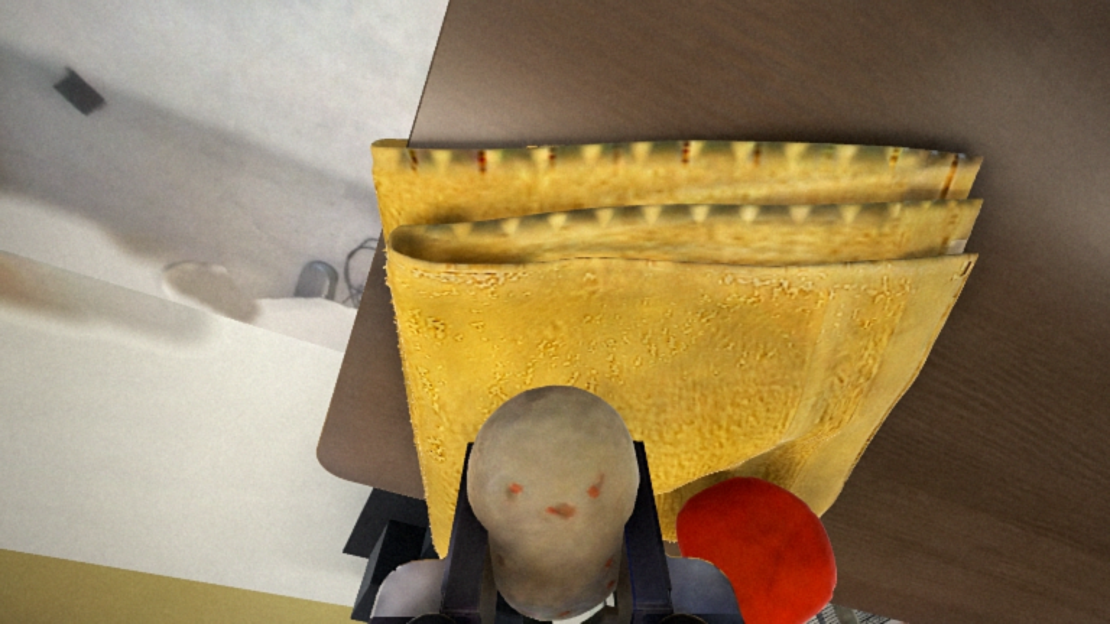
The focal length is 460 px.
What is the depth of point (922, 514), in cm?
23.4
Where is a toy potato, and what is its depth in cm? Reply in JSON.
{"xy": [581, 457], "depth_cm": 8.3}
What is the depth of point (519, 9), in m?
0.11
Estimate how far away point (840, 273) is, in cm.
13.1
